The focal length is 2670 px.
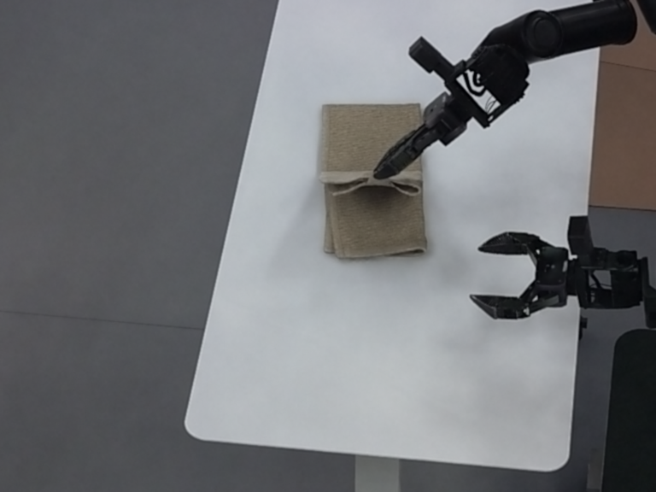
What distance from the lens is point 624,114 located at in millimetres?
5874

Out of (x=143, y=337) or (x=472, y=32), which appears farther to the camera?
(x=143, y=337)

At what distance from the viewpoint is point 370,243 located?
14.456 feet

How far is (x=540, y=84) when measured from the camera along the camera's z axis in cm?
472.8

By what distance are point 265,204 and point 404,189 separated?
27.5 cm

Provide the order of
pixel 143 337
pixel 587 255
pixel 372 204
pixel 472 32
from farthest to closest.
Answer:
pixel 143 337 → pixel 472 32 → pixel 372 204 → pixel 587 255

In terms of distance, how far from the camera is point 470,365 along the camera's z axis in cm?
420.6

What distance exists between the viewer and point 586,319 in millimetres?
5339

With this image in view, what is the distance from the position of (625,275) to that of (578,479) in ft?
3.58

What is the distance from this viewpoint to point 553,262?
411.9cm

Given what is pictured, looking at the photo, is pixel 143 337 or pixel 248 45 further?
pixel 248 45

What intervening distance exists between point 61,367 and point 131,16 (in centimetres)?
114.3

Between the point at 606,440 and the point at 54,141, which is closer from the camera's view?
the point at 606,440

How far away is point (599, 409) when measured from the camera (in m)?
5.22

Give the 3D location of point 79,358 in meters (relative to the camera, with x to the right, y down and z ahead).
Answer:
(-0.497, 0.225, 5.346)

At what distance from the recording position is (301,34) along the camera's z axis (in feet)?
15.86

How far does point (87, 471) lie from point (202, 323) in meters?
0.46

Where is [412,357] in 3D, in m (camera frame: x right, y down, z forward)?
(0.135, 0.176, 4.218)

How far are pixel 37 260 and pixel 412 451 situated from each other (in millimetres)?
1688

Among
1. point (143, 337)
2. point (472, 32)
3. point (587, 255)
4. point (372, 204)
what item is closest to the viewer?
point (587, 255)

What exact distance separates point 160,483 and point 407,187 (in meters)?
1.02

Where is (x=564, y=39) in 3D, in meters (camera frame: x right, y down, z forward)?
(0.380, -0.331, 4.280)

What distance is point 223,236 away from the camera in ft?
18.39
